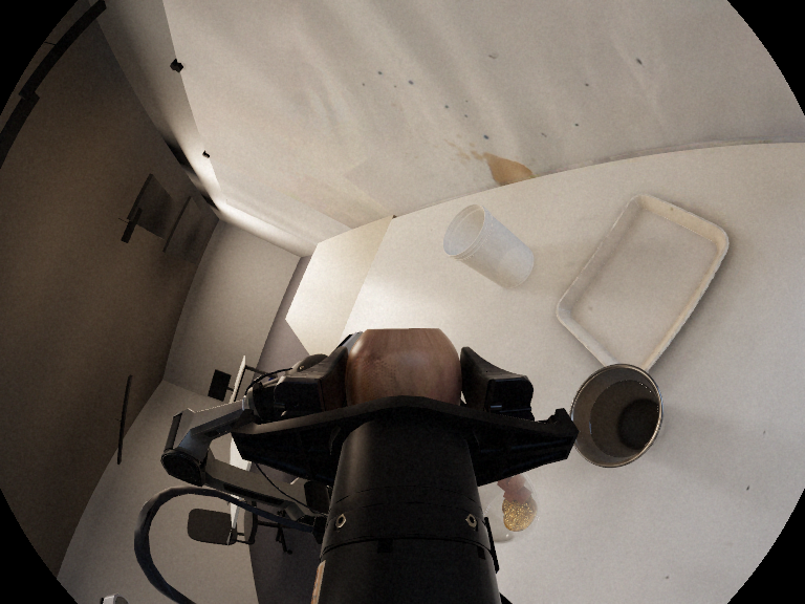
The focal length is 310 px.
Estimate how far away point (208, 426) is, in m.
0.331
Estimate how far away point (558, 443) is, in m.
0.124
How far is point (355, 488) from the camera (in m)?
0.084
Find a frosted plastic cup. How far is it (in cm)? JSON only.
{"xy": [507, 259], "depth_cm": 47.2}
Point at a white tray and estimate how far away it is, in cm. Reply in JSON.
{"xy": [649, 250], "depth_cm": 31.9}
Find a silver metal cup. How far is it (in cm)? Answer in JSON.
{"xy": [630, 413], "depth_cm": 21.5}
